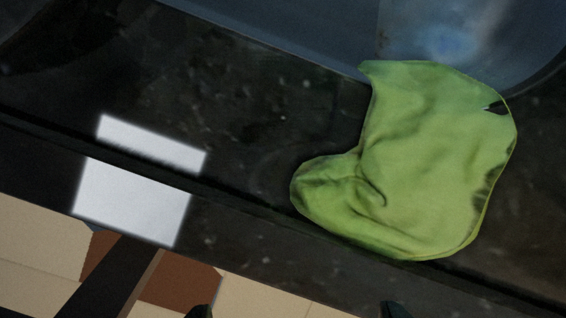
(1) Work out how far the green cloth at x=437, y=125 is from the camera's viewpoint.
a) 64.7 centimetres
b) 30.2 centimetres
c) 14.1 centimetres
Solution: b
(2) How far does the camera sit from the point at x=138, y=199?
a) 22.0 centimetres
b) 30.9 centimetres
Solution: b
(3) How much further away from here is the point at x=72, y=234 than the point at x=13, y=187?
a) 50.3 centimetres
b) 207.7 centimetres
c) 102.2 centimetres
Solution: c
(4) In the actual world, the point at x=437, y=307 is how far from the green cloth at x=437, y=125?
a) 24.5 centimetres
b) 12.7 centimetres
Solution: b
(5) Please report the distance between the lens and the point at x=437, y=307.
a) 32.5 centimetres
b) 8.0 centimetres
c) 65.7 centimetres
d) 16.1 centimetres
Solution: a
(6) How far is the point at x=177, y=120 from me, looking through this camera?
a) 31.1 centimetres
b) 17.0 centimetres
c) 56.8 centimetres
Solution: a
(7) Say the depth of the point at x=535, y=292.
a) 33.9 centimetres
b) 22.7 centimetres
c) 10.2 centimetres
d) 15.2 centimetres
Solution: a
